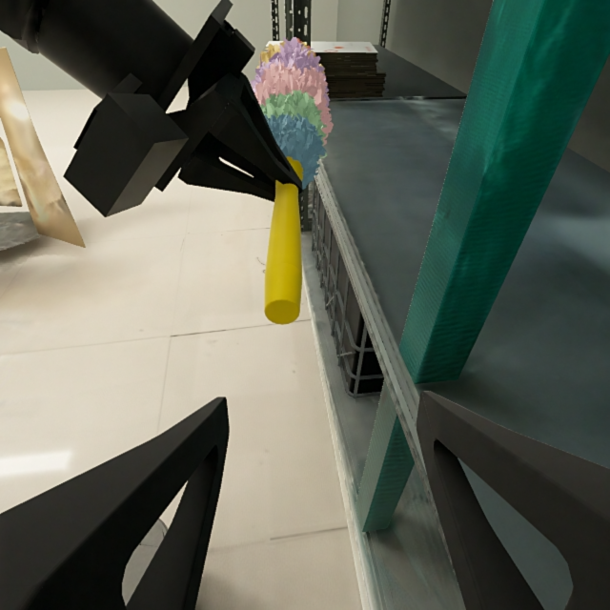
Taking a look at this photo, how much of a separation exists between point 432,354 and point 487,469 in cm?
28.0

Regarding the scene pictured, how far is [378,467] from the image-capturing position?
19.48 inches

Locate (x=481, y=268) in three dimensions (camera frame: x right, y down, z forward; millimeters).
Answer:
(133, -28, 273)

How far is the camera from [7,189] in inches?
52.67

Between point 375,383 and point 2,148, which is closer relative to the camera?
point 375,383

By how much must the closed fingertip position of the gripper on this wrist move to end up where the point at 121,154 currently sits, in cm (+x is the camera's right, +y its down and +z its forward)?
(-7.4, -9.0, 2.3)

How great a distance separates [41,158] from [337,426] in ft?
5.05

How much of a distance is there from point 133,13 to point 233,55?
56mm

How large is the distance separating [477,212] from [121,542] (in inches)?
9.93

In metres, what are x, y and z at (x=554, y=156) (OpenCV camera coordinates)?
(0.151, -0.090, 0.219)

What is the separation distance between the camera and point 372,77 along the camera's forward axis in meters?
1.16

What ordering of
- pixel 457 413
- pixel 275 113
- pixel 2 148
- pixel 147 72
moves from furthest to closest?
1. pixel 2 148
2. pixel 275 113
3. pixel 147 72
4. pixel 457 413

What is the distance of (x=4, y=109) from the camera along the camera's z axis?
1.41m

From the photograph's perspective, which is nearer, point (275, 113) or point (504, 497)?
point (504, 497)

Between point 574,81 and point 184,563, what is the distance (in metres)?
0.27

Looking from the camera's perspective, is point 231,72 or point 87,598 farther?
point 231,72

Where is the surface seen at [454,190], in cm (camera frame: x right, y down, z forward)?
(10.6, -8.2, 25.8)

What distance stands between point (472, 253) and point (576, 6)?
138mm

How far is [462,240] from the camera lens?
0.26 metres

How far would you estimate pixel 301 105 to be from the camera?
0.31 meters

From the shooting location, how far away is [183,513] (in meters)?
0.09

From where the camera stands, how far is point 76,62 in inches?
6.96

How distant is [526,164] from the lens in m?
0.22

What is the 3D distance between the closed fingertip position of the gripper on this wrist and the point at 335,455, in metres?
0.78

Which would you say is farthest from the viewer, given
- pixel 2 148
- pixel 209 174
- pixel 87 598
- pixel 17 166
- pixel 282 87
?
pixel 17 166

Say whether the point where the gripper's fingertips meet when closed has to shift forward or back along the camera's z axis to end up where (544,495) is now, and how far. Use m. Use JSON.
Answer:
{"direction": "back", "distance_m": 0.057}

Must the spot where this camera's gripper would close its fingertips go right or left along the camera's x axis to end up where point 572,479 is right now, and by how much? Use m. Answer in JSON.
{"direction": "right", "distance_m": 0.035}
